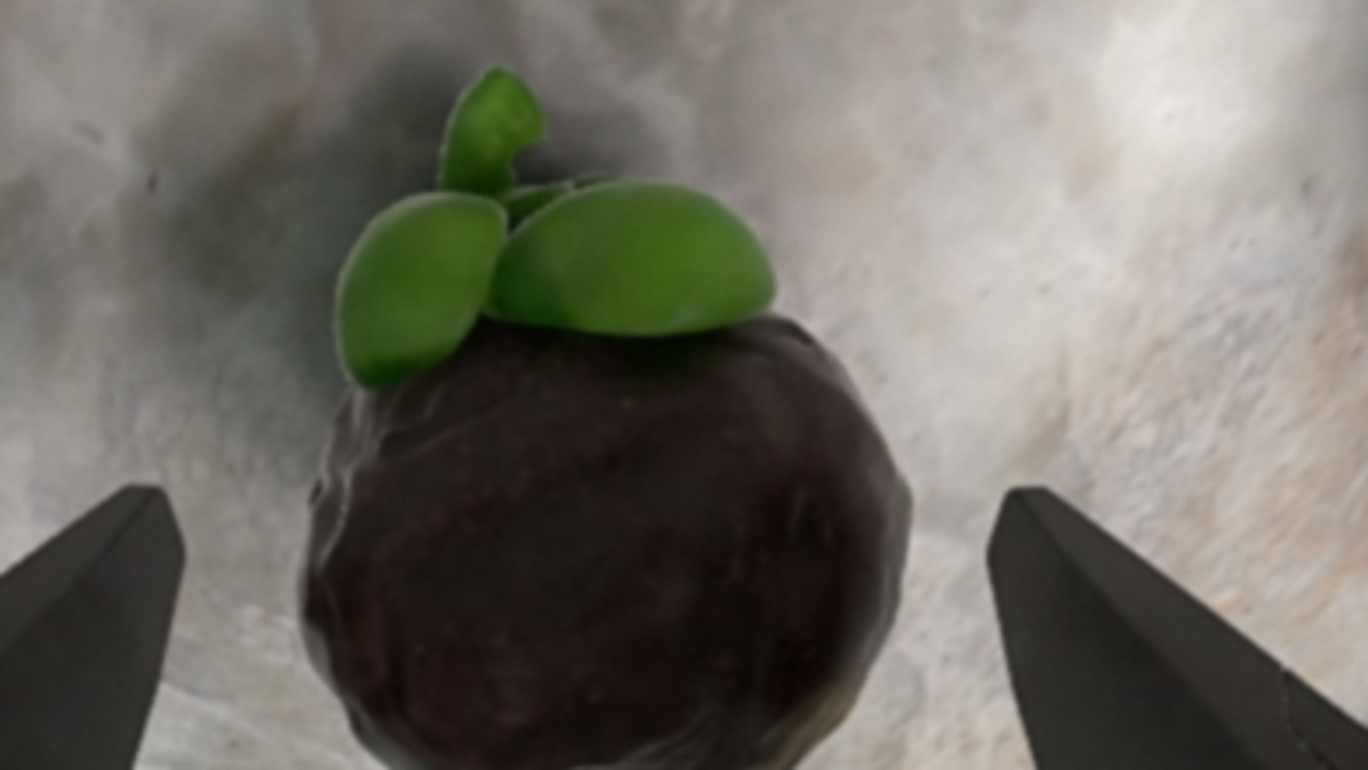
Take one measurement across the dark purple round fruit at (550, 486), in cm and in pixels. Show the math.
True span ≈ 5.4 cm
Endpoints: (339, 353), (864, 684)
Span in the image = √((864 - 339)² + (684 - 353)²) = 621 px
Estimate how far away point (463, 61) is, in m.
0.100
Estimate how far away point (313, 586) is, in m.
0.075
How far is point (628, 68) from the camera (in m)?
0.101
